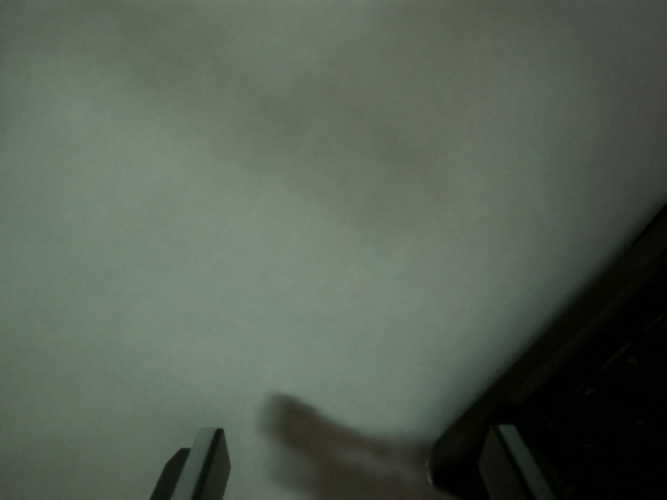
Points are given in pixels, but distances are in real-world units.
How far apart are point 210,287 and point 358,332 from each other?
57mm

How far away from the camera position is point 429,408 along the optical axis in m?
0.134

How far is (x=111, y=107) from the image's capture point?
86mm

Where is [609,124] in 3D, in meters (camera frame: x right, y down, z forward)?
(0.095, -0.043, 0.106)

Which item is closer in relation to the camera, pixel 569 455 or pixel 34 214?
pixel 34 214

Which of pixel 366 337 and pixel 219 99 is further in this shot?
pixel 366 337

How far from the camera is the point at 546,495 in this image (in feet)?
0.249

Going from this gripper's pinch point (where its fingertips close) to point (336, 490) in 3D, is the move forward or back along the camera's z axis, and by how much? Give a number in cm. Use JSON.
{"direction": "forward", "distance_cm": 3.3}

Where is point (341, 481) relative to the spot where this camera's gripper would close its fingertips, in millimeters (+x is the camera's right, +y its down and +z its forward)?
(-3, 49, 31)

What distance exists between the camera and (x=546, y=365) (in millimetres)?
107

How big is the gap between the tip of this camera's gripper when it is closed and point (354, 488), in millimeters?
64

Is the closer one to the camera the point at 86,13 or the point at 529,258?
the point at 86,13

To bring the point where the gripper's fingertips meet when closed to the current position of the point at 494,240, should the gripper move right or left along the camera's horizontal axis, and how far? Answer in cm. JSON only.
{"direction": "right", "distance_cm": 5.3}

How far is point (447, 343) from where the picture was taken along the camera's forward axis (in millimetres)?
125

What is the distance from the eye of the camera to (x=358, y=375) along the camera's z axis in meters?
0.125

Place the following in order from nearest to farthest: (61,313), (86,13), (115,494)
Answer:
(86,13) → (61,313) → (115,494)

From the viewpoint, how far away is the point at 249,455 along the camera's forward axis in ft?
0.426

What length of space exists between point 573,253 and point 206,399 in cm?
15.3

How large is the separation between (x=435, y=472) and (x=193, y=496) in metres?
0.096

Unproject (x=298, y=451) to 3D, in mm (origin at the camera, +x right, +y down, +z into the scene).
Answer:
(-15, 87, 133)

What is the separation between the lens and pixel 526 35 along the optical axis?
0.309ft

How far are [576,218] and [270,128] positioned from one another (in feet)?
0.377

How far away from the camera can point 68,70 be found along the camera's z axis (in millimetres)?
83

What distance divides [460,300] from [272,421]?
0.296ft

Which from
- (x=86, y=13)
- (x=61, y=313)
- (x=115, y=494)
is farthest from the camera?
(x=115, y=494)

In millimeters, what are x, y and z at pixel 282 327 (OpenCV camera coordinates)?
(-19, 29, 114)
